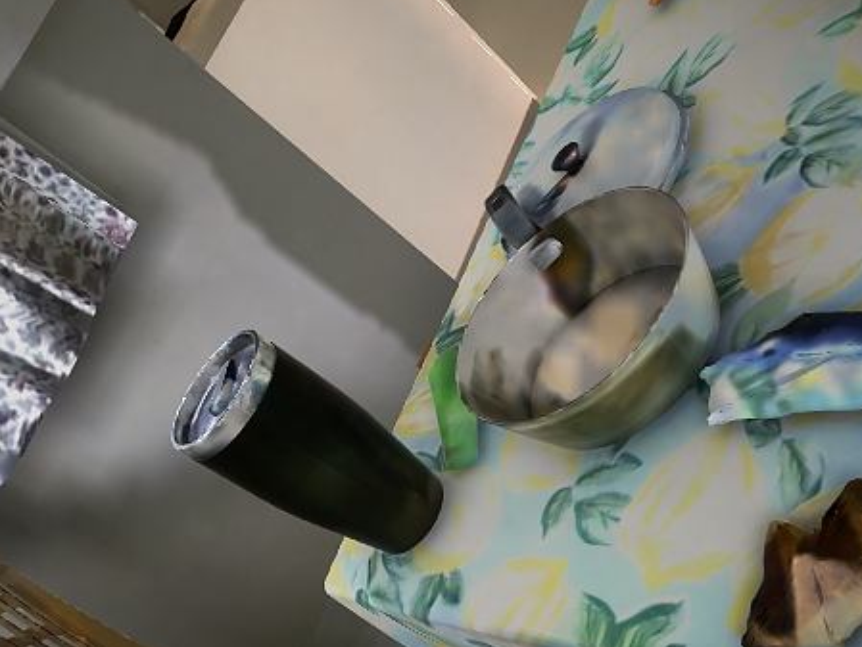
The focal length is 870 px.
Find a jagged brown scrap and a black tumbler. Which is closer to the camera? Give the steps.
Jagged brown scrap: pixel (828, 594), depth ≈ 34.4 cm
Black tumbler: pixel (333, 475), depth ≈ 53.3 cm
Depths: 34.4 < 53.3
Answer: jagged brown scrap
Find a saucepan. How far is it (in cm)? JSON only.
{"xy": [526, 350], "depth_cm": 58.5}
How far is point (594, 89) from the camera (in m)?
0.73
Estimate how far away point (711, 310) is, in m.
0.47
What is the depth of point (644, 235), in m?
0.53
